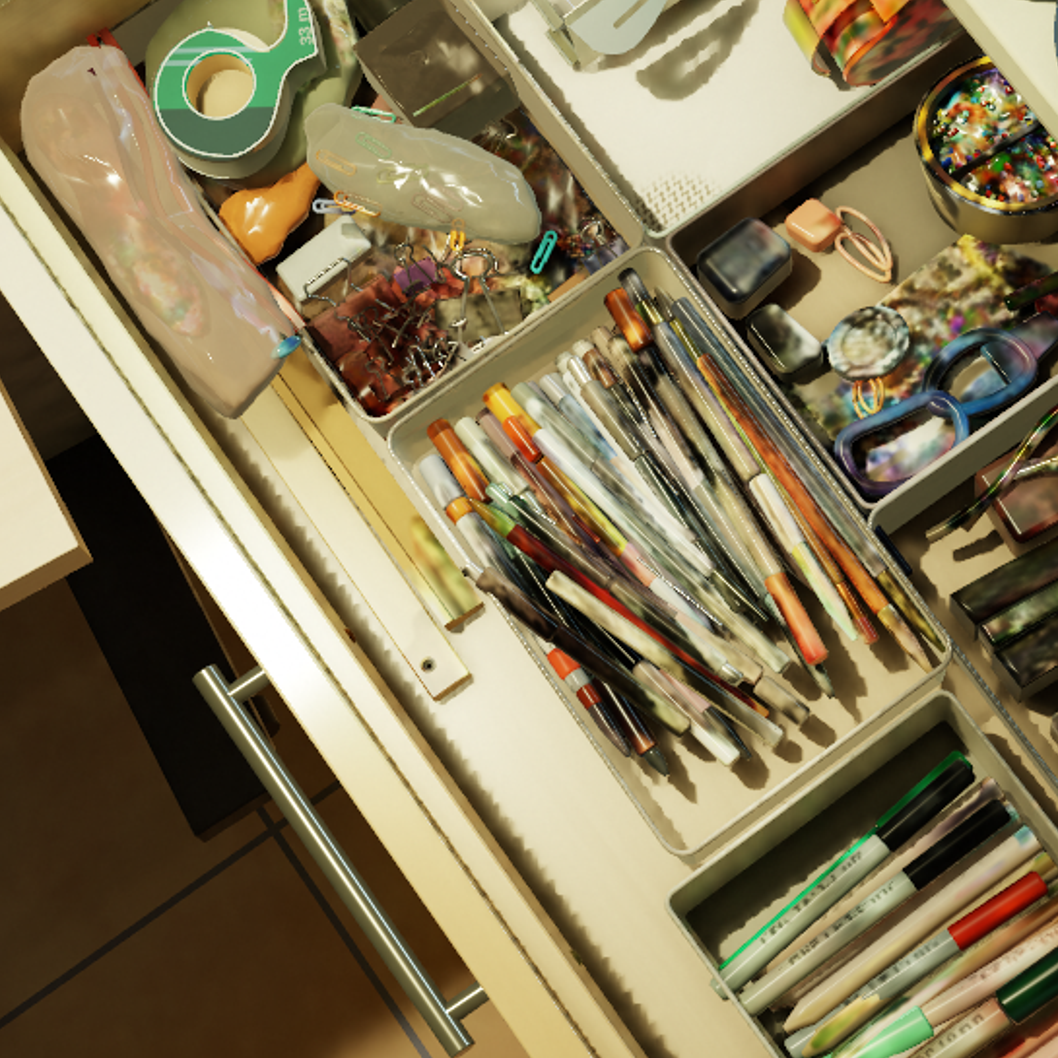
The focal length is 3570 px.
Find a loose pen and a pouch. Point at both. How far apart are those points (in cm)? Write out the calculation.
Loose pen: at (703, 393), depth ≈ 154.1 cm
Pouch: at (76, 109), depth ≈ 156.3 cm
Offset across the image ≈ 30.1 cm
Depth offset = 156.3 - 154.1 = 2.2 cm
Distance = √(offset across the image² + depth offset²) = √(30.1² + 2.2²) = 30.2 cm
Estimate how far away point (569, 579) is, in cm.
151.7
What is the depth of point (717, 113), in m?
1.621
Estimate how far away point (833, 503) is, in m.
1.526
